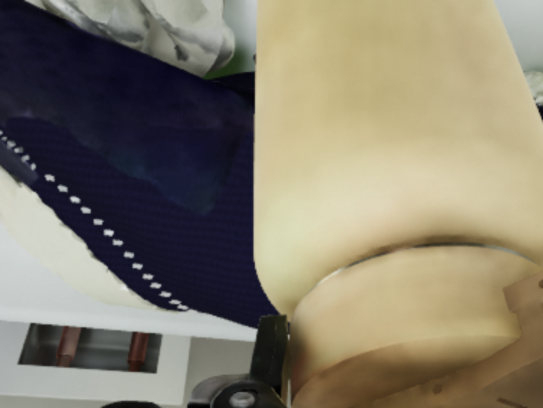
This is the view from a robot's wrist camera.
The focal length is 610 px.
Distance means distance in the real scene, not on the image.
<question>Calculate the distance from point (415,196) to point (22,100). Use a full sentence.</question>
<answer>The segment joining point (415,196) and point (22,100) has a length of 26.3 centimeters.</answer>
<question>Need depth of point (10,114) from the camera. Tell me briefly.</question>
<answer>In camera coordinates, point (10,114) has a depth of 33.5 centimeters.</answer>
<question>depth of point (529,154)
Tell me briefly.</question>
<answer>The camera is separated from point (529,154) by 14.1 centimeters.</answer>
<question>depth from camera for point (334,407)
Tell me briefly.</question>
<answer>The z-distance from the camera to point (334,407) is 14.0 centimeters.</answer>
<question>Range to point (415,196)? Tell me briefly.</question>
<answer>Point (415,196) sits 13.4 centimeters from the camera.</answer>
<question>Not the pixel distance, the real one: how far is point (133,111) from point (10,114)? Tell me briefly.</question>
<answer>distance from point (133,111) to point (10,114) is roughly 6.5 centimeters</answer>
